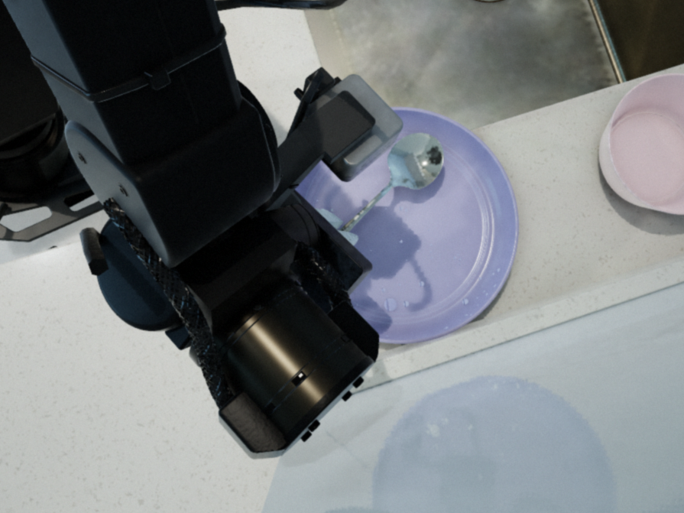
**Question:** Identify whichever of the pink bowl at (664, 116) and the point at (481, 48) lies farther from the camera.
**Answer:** the point at (481, 48)

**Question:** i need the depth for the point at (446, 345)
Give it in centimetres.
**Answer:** around 45.6 centimeters

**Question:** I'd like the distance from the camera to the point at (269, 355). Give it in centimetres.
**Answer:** around 23.6 centimeters

